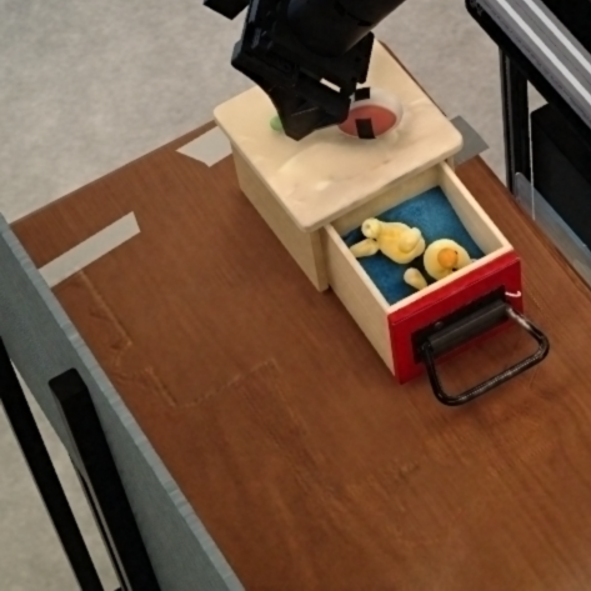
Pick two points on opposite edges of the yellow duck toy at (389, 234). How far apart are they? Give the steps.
Physical size ≈ 2.7 cm
Endpoints: (386, 256), (391, 222)
Size in the image = √((391 − 386)² + (256 − 222)²) = 34 px
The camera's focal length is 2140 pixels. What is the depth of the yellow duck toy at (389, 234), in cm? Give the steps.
Depth = focal length × physical size ÷ size in the image = 2140 × 2.7 ÷ 34 = 169.9 cm
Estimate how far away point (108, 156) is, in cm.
270.1
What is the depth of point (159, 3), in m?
2.85
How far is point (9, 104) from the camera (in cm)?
276.5
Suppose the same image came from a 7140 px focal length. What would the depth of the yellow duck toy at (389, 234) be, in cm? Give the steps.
Depth = focal length × physical size ÷ size in the image = 7140 × 2.7 ÷ 34 = 567.0 cm
